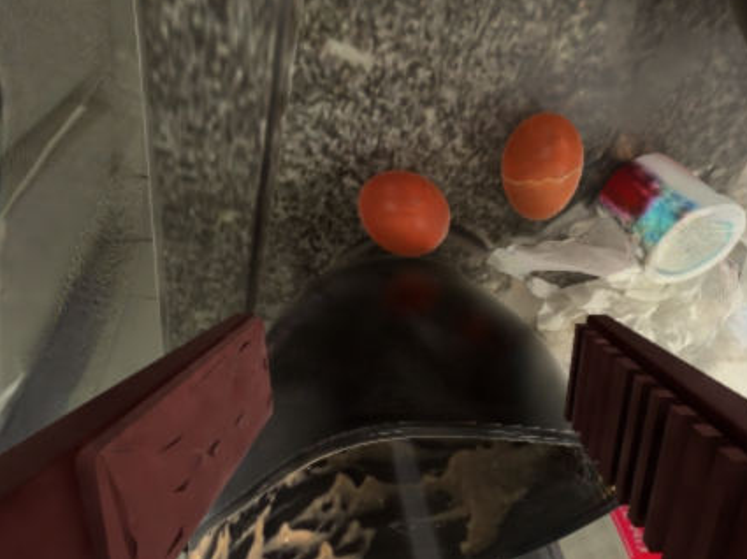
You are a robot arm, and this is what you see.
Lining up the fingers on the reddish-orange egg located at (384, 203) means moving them 2 centimetres left and 3 centimetres up.
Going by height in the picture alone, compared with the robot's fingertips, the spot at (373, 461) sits lower.
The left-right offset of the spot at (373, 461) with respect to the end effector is 4 centimetres left.
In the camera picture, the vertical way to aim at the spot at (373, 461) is down.
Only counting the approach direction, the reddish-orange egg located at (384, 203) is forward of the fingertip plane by 14 centimetres.
